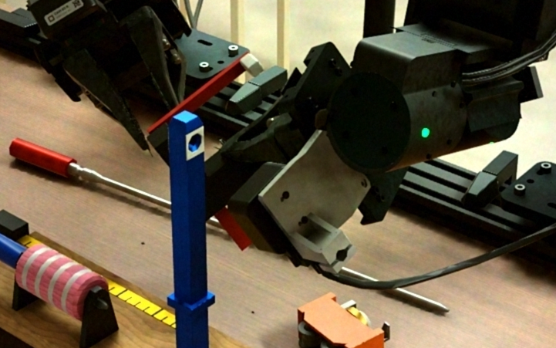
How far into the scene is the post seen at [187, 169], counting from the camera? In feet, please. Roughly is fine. 3 feet.
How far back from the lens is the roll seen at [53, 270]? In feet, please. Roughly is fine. 3 feet.
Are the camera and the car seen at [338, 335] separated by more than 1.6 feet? Yep.
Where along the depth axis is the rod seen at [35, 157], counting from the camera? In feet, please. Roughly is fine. 5 feet.
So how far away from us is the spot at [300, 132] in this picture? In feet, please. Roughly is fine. 3 feet.
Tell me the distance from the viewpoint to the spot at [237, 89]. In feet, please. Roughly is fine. 5 feet.
